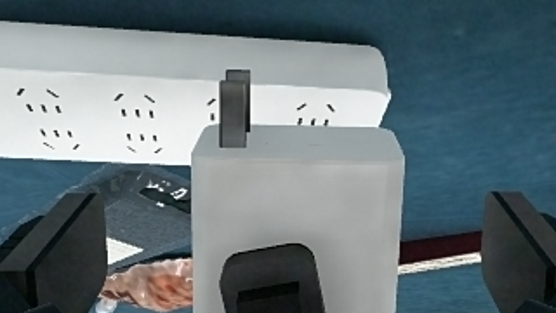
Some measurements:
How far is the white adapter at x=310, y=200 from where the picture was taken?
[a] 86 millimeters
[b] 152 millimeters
[b] 152 millimeters
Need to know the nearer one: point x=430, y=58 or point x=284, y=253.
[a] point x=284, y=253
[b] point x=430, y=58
[a] point x=284, y=253
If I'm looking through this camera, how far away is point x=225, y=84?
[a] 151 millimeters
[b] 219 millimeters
[a] 151 millimeters
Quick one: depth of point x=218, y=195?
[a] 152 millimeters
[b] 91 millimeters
[a] 152 millimeters
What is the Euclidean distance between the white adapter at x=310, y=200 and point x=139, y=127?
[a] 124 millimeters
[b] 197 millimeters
[b] 197 millimeters
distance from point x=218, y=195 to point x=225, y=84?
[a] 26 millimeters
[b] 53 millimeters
[a] 26 millimeters
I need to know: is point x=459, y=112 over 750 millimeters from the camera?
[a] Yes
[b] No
[b] No
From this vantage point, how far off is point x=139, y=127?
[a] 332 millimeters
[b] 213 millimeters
[a] 332 millimeters
